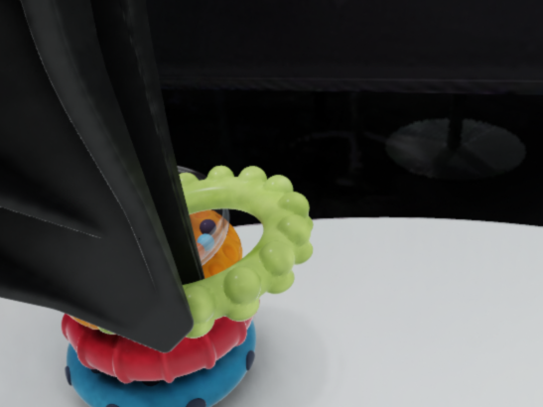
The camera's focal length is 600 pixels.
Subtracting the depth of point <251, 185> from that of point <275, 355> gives 134 mm.
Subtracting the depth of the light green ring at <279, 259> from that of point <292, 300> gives 206 mm.
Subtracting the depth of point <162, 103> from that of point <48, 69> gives -42 mm.
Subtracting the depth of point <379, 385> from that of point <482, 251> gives 88 mm.
